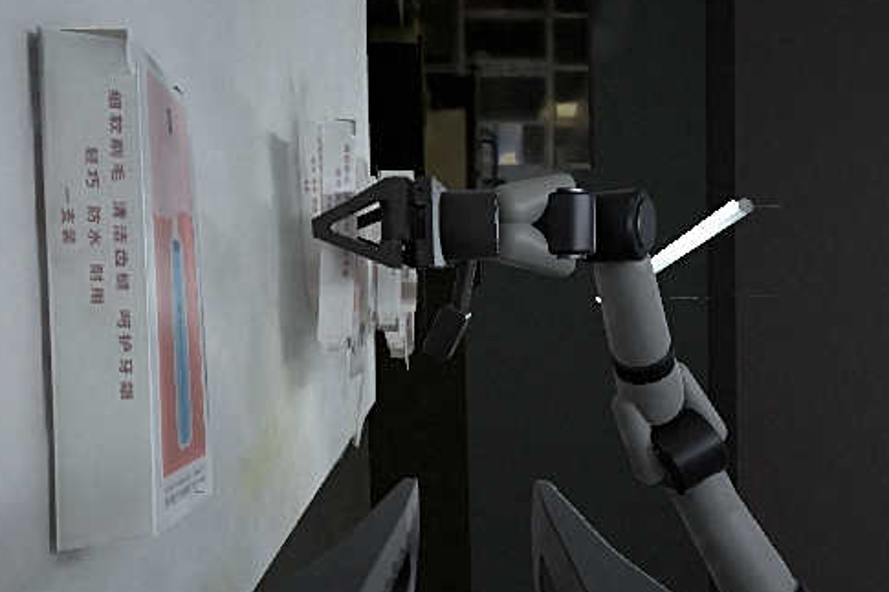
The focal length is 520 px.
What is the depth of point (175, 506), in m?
0.195
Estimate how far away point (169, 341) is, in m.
0.194
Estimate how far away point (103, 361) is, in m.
0.175
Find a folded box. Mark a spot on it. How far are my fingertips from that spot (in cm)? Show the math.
Where the fingertips would meet: at (475, 503), depth ≈ 11.3 cm
Folded box: at (136, 118), depth ≈ 17.7 cm
Forward = object depth - fingertip depth = 17.7 - 11.3 = 6.4 cm
Right of the fingertips ≈ -11.5 cm
Down from the fingertips ≈ -11.1 cm
Distance = sqrt(forward^2 + right^2 + down^2) = sqrt(6.4^2 + (-11.5)^2 + (-11.1)^2) = 17.2 cm
